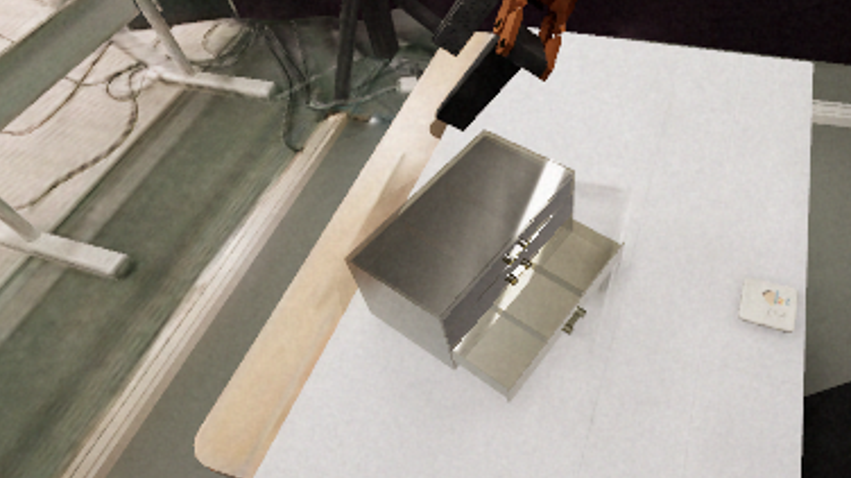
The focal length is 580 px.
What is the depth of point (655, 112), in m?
0.837
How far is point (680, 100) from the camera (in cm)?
84.8
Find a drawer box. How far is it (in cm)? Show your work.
Location: (521, 286)
Endpoints: (414, 344), (574, 170)
Size in the image = sqrt((574 - 414)^2 + (344 - 170)^2) = 236 px
Physical size: about 25.3 cm
Distance from the camera = focal length * physical size / size in the image = 580 * 25.3 / 236 = 62.2 cm
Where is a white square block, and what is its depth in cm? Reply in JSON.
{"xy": [761, 311], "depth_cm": 62.6}
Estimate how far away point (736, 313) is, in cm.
63.4
